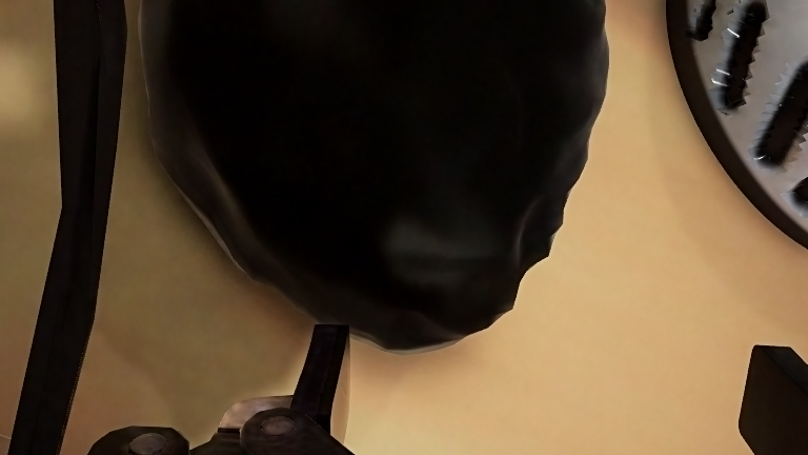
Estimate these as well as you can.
required gripper move to reach the surface at [36, 31] (cm) = 14.8 to the left, 6.8 up, 8.1 forward
the surface at [1, 85] forward separation from the gripper tips along the approach axis (cm) = 6.9
the surface at [1, 85] lateral offset from jaws (cm) = 15.5 to the left
Wrist image vertical direction from the gripper axis for the surface at [1, 85] = up
